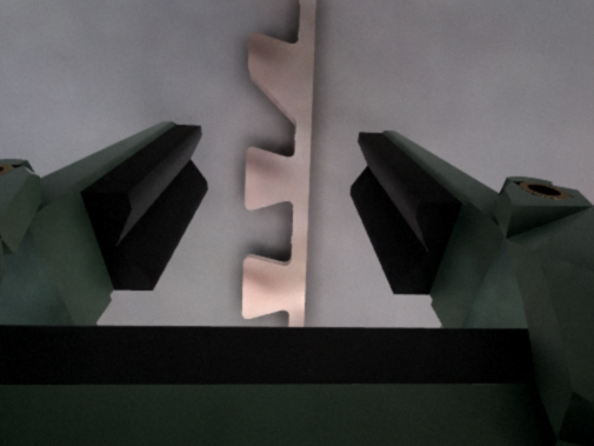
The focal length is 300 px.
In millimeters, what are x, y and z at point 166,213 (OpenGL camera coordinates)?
(-31, 2, -72)

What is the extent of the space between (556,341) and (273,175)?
113mm

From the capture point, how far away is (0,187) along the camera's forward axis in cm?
3.6

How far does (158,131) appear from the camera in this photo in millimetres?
80

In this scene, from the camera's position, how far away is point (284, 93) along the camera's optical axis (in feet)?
0.408

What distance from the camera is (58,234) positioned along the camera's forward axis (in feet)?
0.144

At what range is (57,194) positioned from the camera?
4.5cm

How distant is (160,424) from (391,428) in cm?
1.4

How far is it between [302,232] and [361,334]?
10.3 centimetres

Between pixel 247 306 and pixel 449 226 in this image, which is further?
pixel 247 306

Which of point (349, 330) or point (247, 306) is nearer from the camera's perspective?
point (349, 330)

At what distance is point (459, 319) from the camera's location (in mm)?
52

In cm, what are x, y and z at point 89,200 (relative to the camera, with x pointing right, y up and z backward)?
(-3.4, 0.4, -4.9)

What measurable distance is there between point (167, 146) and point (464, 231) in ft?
0.216

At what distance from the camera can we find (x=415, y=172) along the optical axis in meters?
0.064

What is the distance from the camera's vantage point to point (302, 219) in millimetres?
128

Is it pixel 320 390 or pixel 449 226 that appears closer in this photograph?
pixel 320 390
